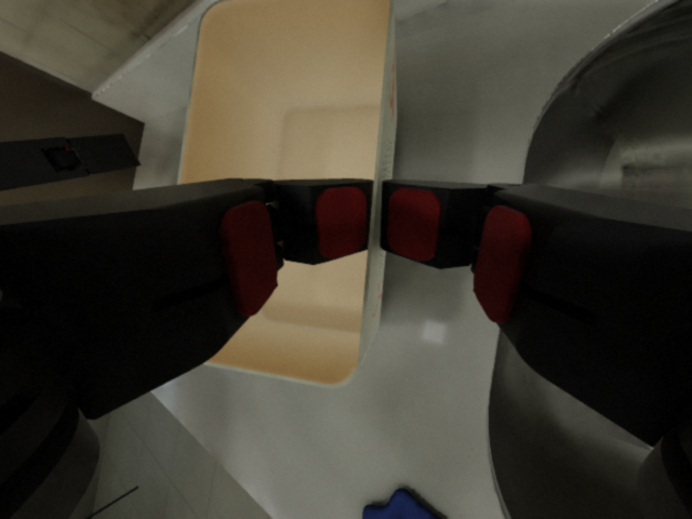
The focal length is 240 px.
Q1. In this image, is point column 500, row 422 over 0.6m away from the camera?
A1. no

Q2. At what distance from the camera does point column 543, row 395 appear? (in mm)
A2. 276mm

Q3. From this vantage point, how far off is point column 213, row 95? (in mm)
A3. 174mm

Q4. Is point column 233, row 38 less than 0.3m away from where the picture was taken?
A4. yes

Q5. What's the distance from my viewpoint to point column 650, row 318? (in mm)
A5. 38mm

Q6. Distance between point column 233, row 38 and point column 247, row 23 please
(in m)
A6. 0.016m

